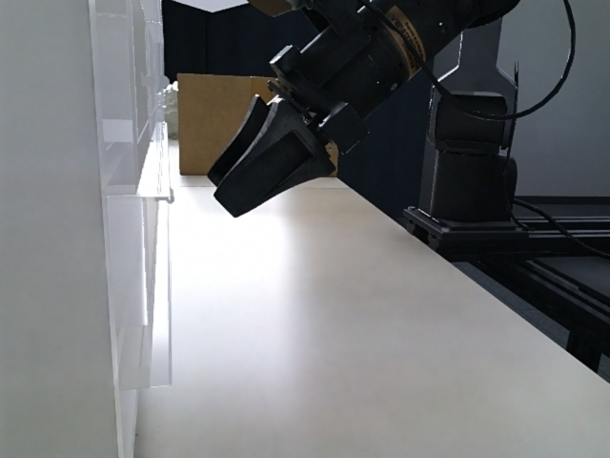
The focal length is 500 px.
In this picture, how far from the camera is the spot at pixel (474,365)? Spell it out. thirty-five centimetres
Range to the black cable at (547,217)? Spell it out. sixty-three centimetres
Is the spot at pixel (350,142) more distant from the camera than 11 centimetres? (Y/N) Y
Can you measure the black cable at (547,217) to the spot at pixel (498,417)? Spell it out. forty-one centimetres
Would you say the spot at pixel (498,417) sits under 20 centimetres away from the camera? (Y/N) N
